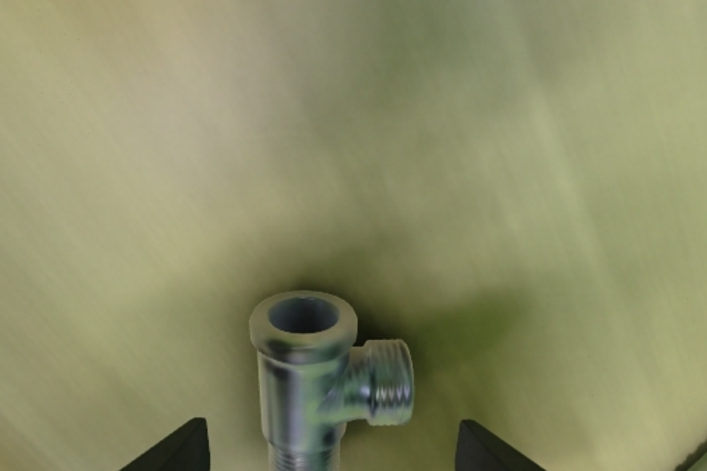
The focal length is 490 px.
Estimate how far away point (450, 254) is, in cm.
12.9
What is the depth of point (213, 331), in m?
0.14
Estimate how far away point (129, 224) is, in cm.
12.6
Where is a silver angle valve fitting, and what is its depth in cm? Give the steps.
Position in the image: (320, 363)
Opposite edges: (259, 400), (413, 381)
Size in pixels = sqrt((413 - 259)^2 + (400 - 381)^2) = 155 px
True size: about 3.9 cm
Distance = focal length * true size / size in pixels = 490 * 3.9 / 155 = 12.3 cm
